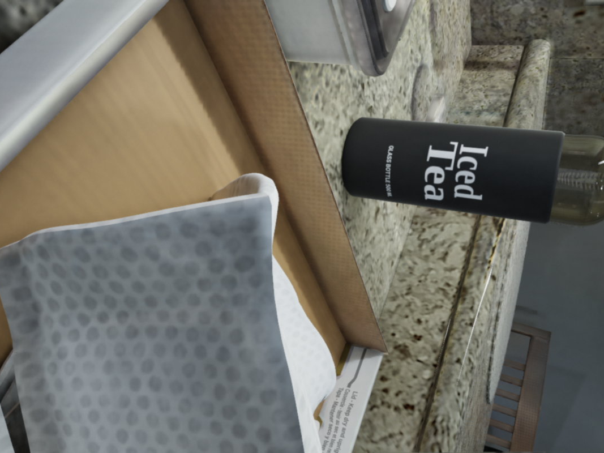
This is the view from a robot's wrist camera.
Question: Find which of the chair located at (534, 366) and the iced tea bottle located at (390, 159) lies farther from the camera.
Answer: chair

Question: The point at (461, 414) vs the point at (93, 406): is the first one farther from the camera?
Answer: yep

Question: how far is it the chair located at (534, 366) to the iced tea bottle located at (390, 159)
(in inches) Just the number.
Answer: 52.3

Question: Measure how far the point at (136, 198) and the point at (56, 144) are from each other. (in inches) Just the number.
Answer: 1.8

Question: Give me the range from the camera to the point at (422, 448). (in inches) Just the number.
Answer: 19.6

